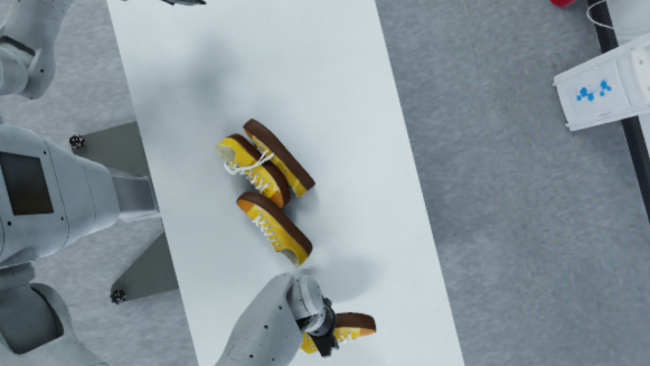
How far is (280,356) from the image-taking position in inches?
21.66

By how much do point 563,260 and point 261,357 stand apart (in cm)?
184.8

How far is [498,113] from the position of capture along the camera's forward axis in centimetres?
185.1

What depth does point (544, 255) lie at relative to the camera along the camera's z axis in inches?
72.59

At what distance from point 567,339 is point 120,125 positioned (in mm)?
2375

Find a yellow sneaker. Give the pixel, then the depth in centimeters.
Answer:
(265,212), 89.4 centimeters

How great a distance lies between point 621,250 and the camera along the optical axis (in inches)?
74.17

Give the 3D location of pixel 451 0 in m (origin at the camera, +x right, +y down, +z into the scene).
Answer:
(0.614, -0.890, 1.852)

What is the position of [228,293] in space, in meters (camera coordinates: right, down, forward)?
(-0.259, 0.298, 0.955)

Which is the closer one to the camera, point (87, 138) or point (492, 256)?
point (87, 138)

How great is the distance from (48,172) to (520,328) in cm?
202.1

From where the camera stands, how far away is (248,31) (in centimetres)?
99.1

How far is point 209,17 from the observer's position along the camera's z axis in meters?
0.982

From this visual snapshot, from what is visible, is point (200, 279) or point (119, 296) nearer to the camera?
point (200, 279)

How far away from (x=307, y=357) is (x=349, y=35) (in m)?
0.885

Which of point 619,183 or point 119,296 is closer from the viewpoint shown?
point 119,296

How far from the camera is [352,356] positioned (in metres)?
0.980

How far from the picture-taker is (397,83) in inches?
71.19
